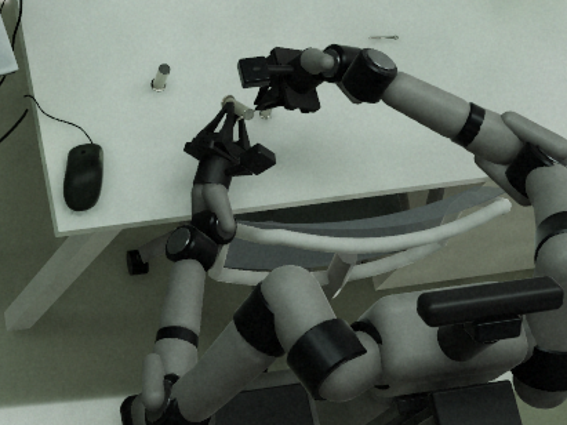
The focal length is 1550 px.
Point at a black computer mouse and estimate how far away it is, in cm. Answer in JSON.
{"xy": [80, 184], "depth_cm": 246.5}
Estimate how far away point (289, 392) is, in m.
2.983
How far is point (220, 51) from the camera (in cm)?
262.8
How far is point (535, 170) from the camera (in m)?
2.187
